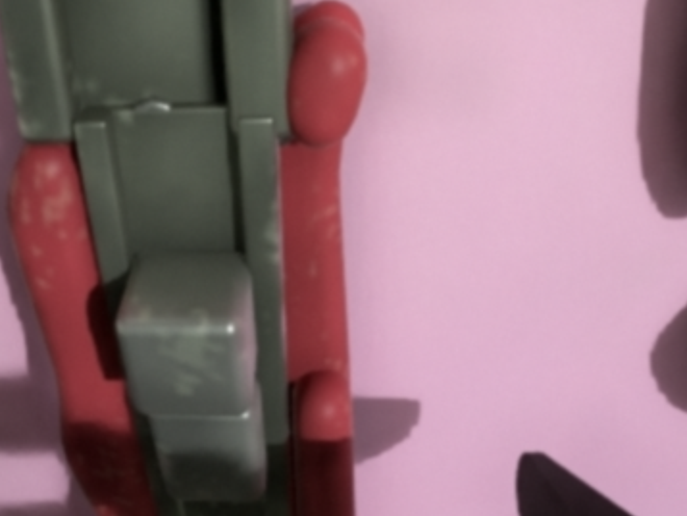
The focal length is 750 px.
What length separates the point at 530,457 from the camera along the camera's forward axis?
73 mm

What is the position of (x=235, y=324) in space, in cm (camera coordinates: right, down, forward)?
(-0.8, 0.5, 5.7)

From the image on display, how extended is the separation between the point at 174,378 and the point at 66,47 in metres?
0.028

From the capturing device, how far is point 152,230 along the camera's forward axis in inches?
2.47

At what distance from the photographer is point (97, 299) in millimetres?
65

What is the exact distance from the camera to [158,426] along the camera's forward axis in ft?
0.220

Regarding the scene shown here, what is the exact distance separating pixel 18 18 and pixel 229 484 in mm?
48

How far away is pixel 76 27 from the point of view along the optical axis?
0.173 feet

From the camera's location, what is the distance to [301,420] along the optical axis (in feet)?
0.245

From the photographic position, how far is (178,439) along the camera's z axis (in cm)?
6.8

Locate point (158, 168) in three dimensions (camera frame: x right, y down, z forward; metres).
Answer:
(-0.015, -0.007, 0.059)

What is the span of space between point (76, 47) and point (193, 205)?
0.016 metres

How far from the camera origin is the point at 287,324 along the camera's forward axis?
0.073 meters
